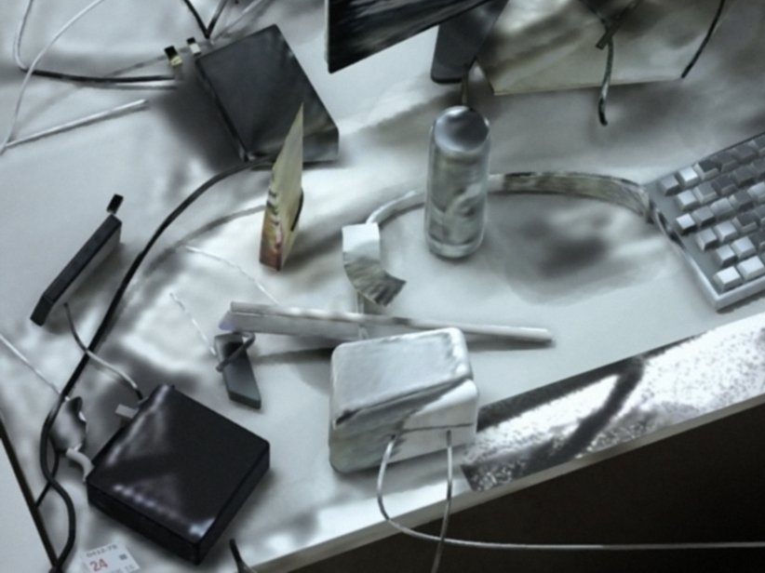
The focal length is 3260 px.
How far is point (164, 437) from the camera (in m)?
2.63
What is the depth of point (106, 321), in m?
2.73
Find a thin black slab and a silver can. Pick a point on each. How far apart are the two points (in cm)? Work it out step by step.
Thin black slab: at (46, 307), depth: about 270.7 cm
Silver can: at (449, 224), depth: about 275.2 cm
Gap in the image plane: about 34.1 cm
Depth gap = 275.2 - 270.7 = 4.5 cm
Total distance = sqrt(gap in the image plane^2 + depth gap^2) = sqrt(34.1^2 + 4.5^2) = 34.4 cm
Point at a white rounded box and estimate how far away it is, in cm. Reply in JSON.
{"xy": [420, 358], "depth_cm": 264.2}
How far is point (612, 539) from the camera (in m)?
3.47
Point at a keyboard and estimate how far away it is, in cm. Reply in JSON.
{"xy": [743, 249], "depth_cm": 278.6}
